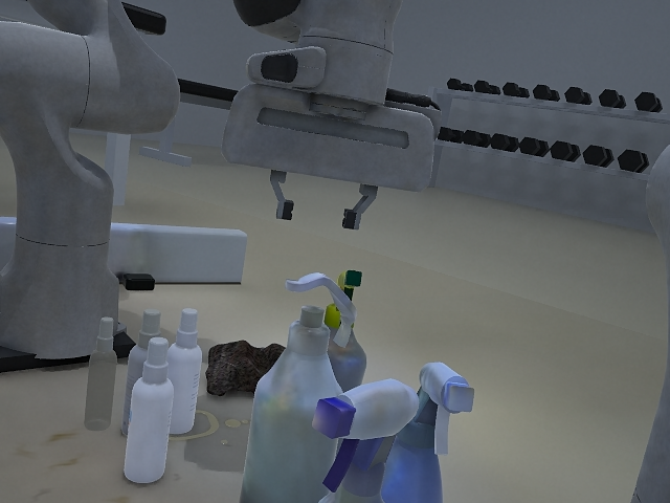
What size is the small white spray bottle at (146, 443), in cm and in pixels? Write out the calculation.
True span ≈ 9.6 cm
Opposite edges: (143, 482), (153, 383)
Apparent span = √((153 - 143)² + (482 - 383)²) = 100 px
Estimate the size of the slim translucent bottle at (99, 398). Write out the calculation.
True span ≈ 8.5 cm
Opposite edges: (96, 430), (104, 352)
Apparent span = √((104 - 96)² + (430 - 352)²) = 78 px
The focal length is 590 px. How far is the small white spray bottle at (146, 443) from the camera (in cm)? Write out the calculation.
Distance from the camera = focal length × true span / apparent span = 590 × 9.6 / 100 = 56.6 cm
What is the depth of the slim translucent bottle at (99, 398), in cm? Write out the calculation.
Distance from the camera = focal length × true span / apparent span = 590 × 8.5 / 78 = 64.3 cm
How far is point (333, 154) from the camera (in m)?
0.55
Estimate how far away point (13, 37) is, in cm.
64.2
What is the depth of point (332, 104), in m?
0.53
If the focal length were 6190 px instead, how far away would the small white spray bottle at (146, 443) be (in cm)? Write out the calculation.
Distance from the camera = focal length × true span / apparent span = 6190 × 9.6 / 100 = 594.2 cm
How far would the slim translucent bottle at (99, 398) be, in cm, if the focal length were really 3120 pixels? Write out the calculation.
Distance from the camera = focal length × true span / apparent span = 3120 × 8.5 / 78 = 340.0 cm
